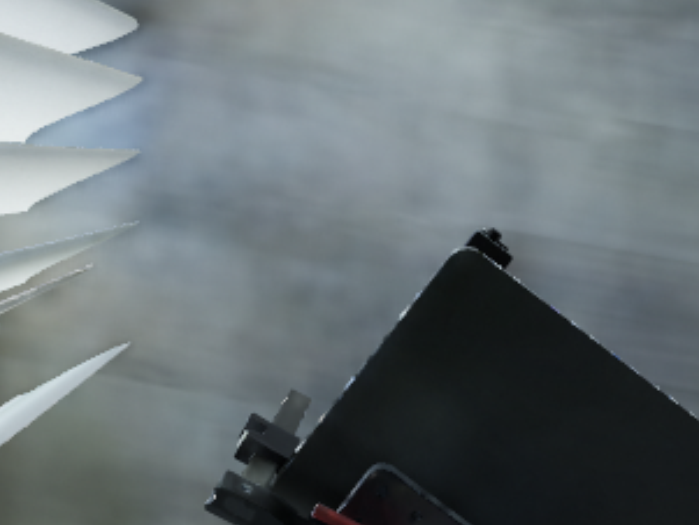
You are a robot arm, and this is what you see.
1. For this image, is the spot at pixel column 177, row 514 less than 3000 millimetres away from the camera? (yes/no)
yes
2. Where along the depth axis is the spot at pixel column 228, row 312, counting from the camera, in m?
Approximately 1.366 metres.
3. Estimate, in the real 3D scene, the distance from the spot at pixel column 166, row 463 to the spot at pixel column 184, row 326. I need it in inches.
Looks like 8.2 inches.
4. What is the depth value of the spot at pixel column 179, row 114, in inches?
That's 52.8 inches.
